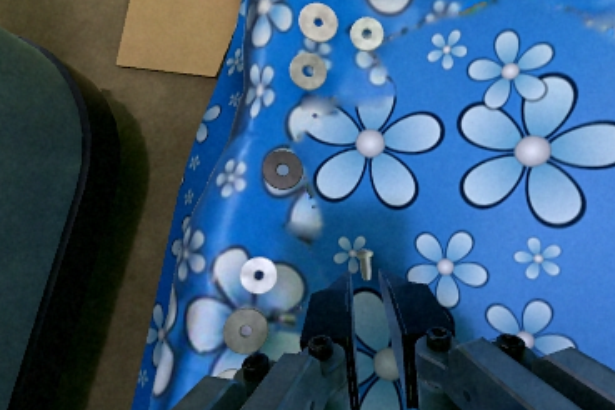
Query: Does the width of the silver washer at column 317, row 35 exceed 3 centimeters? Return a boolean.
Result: false
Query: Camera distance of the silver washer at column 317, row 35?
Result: 155 millimeters
